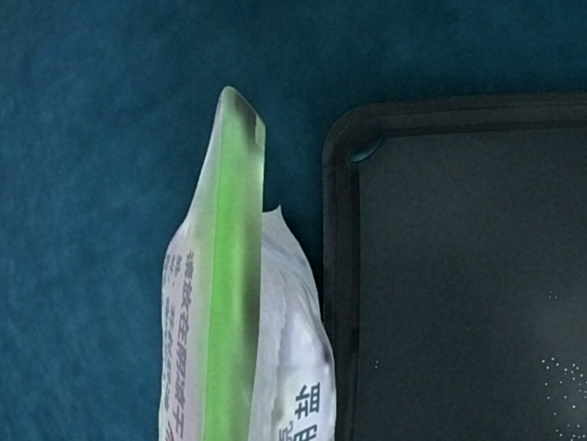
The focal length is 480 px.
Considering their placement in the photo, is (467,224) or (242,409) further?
(467,224)

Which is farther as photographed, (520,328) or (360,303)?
(360,303)

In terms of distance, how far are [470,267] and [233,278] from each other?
0.13m

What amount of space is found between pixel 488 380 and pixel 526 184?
2.82 inches

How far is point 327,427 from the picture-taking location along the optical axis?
13.6cm

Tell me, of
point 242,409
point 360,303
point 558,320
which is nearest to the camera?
point 242,409

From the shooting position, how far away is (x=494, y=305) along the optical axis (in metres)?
0.16

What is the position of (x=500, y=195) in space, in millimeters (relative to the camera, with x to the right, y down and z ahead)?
(74, -9, 163)

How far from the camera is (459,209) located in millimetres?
168

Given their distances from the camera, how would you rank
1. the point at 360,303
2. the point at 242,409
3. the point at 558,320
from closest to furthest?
the point at 242,409
the point at 558,320
the point at 360,303

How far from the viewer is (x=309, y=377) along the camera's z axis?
13.1cm

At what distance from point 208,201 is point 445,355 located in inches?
5.16

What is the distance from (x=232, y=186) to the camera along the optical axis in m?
0.06

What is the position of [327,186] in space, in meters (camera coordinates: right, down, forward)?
(0.012, -0.012, 0.172)

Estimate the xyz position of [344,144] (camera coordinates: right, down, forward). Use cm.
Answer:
(1.9, -2.7, 17.4)

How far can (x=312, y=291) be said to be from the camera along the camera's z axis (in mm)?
183

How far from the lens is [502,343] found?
161mm

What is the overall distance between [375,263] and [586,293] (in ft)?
0.26

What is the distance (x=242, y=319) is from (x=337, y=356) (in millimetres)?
126

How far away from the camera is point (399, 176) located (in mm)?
177

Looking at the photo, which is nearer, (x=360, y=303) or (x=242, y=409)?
(x=242, y=409)

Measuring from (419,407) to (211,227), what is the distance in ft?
0.46

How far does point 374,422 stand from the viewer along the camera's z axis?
178 millimetres
